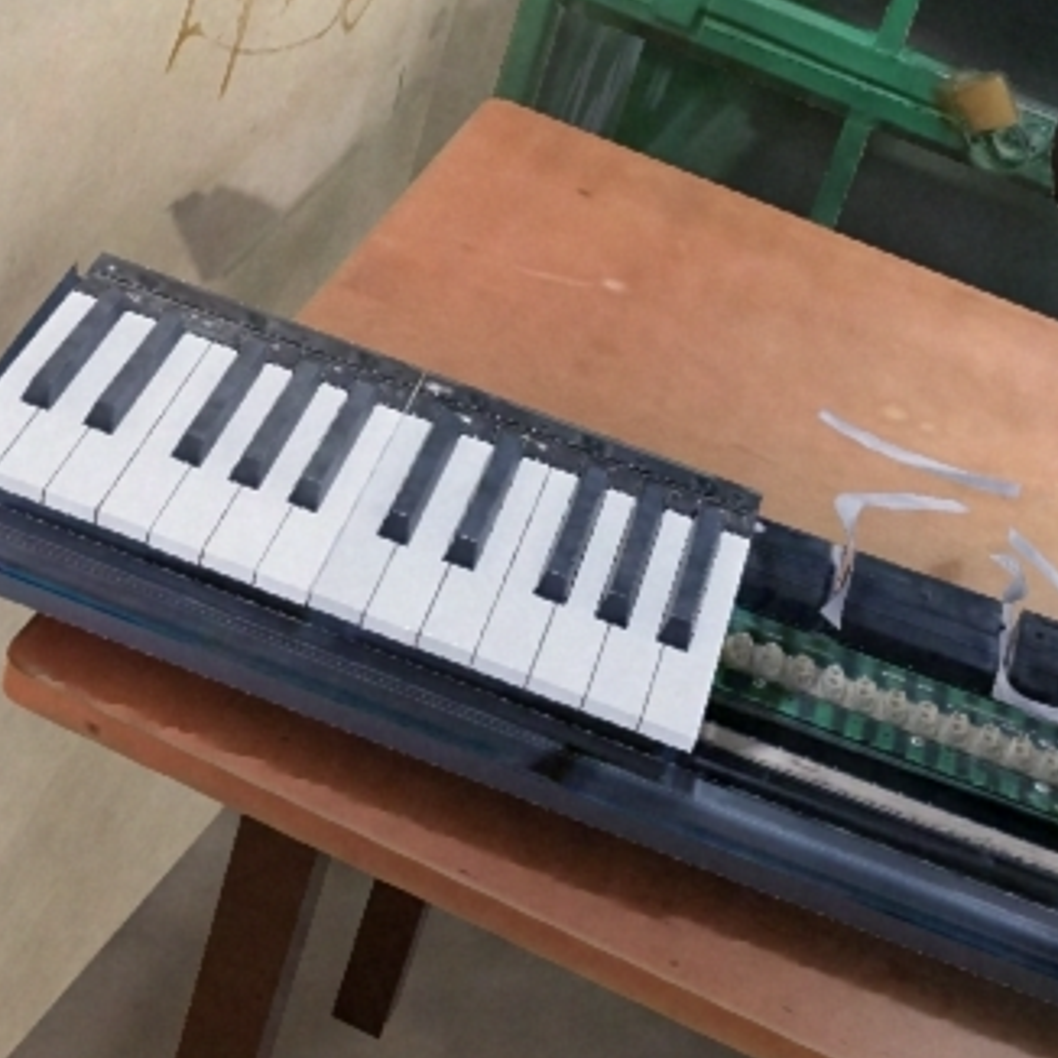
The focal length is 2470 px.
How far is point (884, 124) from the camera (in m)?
1.547
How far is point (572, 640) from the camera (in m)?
1.015
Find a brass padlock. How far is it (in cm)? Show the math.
Position in the image: (988, 92)
Edges: (977, 78), (1035, 165)
Span in pixels = sqrt((1035 - 977)^2 + (165 - 78)^2) = 105 px
Physical span ≈ 6.6 cm
Depth = focal length * physical span / span in pixels = 2470 * 6.6 / 105 = 155.3 cm
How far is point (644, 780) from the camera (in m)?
1.000
